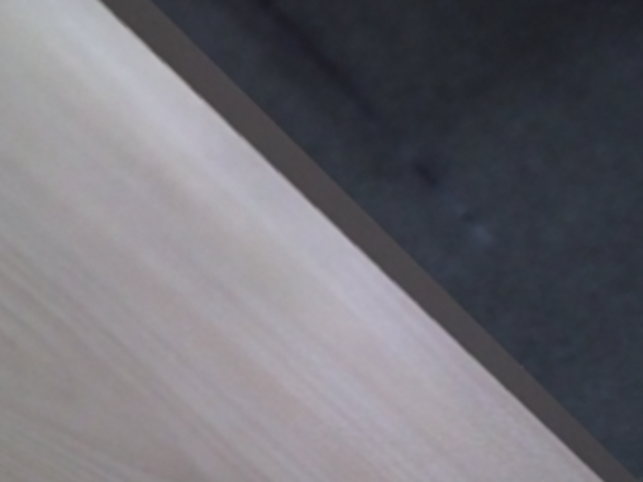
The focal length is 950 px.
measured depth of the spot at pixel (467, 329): 21.0 cm
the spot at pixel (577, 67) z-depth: 86.0 cm
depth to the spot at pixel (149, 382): 20.2 cm
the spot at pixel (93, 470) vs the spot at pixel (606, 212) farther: the spot at pixel (606, 212)
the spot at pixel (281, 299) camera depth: 19.1 cm
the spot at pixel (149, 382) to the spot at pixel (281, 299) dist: 3.6 cm
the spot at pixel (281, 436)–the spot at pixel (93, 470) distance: 4.5 cm
